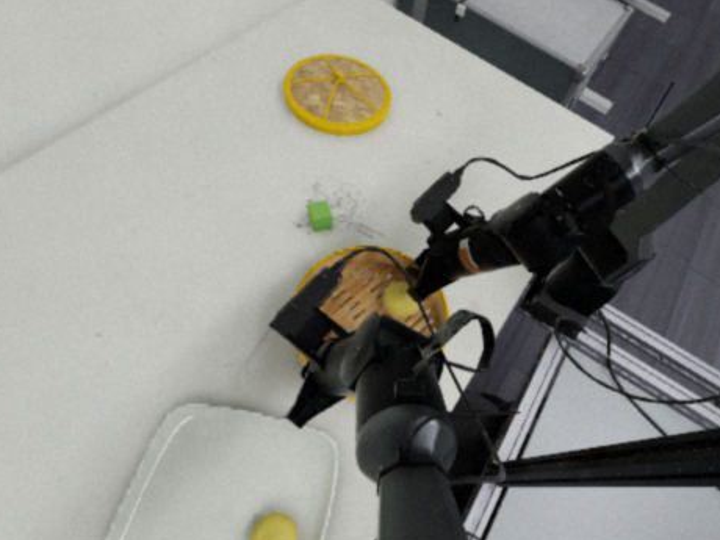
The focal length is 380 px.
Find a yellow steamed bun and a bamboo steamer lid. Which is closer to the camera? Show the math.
Yellow steamed bun: pixel (277, 526), depth ~ 43.5 cm
Bamboo steamer lid: pixel (331, 90), depth ~ 74.1 cm
Depths: 43.5 < 74.1
Closer: yellow steamed bun
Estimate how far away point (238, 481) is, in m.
0.475
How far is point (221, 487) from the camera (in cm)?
47.0
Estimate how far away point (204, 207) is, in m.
0.632
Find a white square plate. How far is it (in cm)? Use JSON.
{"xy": [254, 470], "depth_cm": 48.3}
